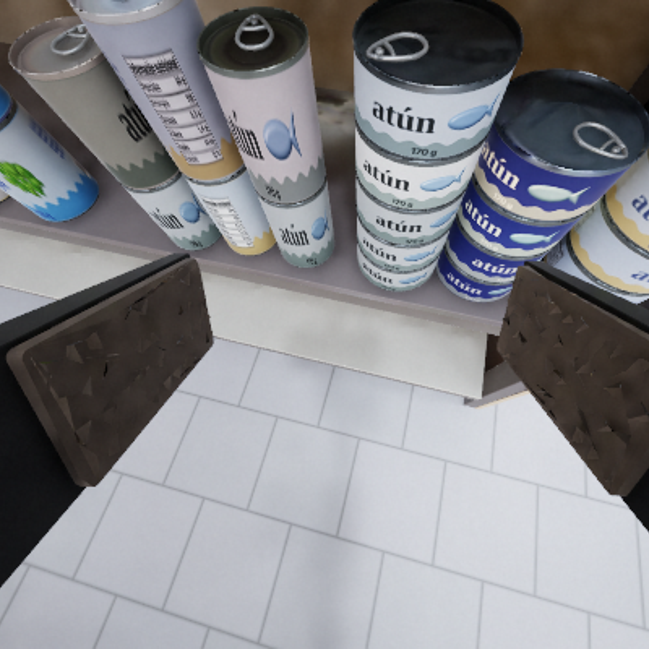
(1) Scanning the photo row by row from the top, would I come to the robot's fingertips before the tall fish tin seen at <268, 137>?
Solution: No.
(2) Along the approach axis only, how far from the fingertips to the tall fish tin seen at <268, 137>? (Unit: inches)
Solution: Approximately 5.6 in.
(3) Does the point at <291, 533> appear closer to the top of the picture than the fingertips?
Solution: No.
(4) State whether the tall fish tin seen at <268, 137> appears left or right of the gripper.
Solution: Left!
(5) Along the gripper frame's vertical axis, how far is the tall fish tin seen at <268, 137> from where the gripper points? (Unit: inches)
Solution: Move 2.0 in up.
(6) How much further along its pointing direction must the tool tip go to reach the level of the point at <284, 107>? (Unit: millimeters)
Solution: Around 135 mm to go.
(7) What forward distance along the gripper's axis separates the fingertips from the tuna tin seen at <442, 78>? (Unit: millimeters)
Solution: Roughly 105 mm ahead of the tips.
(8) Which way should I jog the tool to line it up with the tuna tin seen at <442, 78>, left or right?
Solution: Confirmed: right.
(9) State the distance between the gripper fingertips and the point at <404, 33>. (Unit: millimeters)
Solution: Around 159 mm to the point at <404, 33>.
